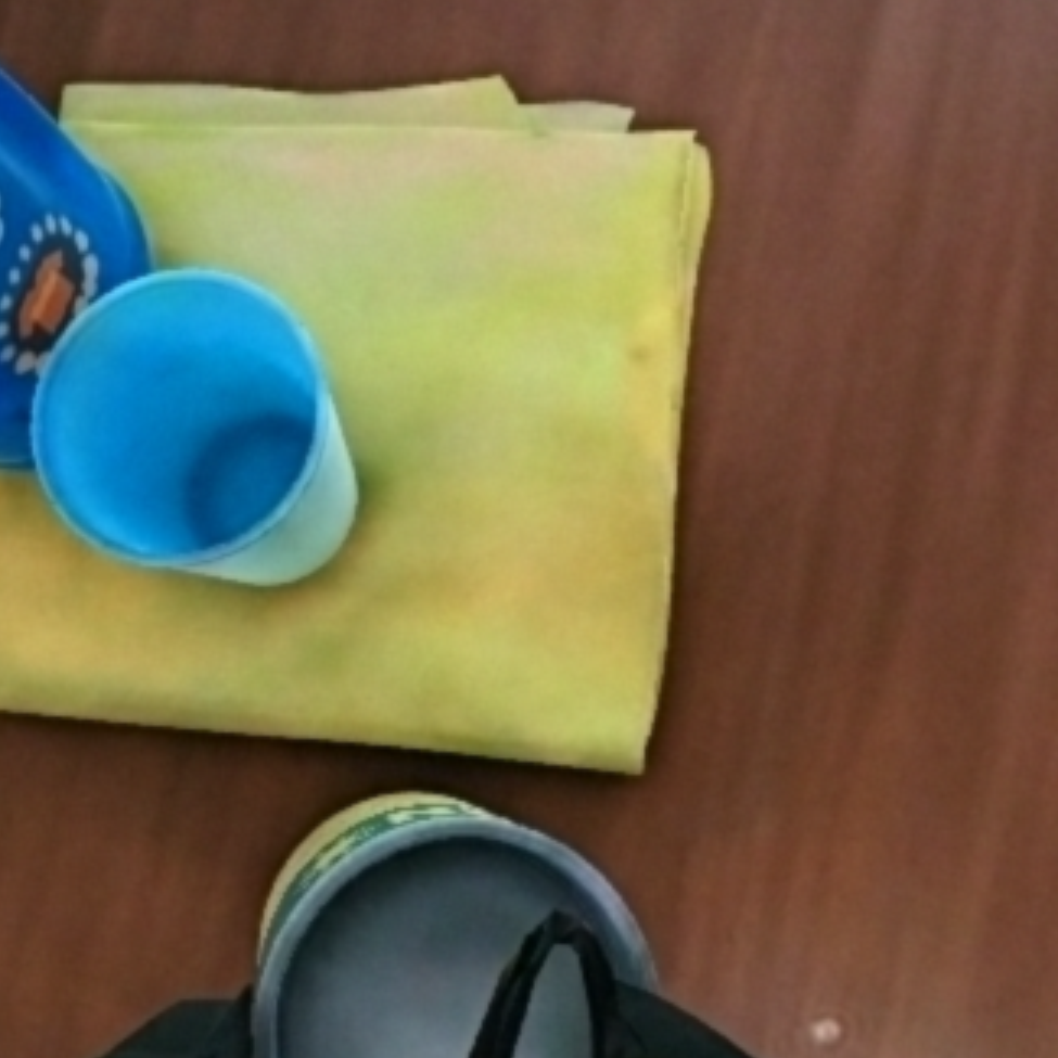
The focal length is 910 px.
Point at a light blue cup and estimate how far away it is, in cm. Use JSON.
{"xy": [196, 366], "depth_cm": 17.9}
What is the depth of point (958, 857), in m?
0.196
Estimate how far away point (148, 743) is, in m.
0.214
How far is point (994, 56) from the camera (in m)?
0.214
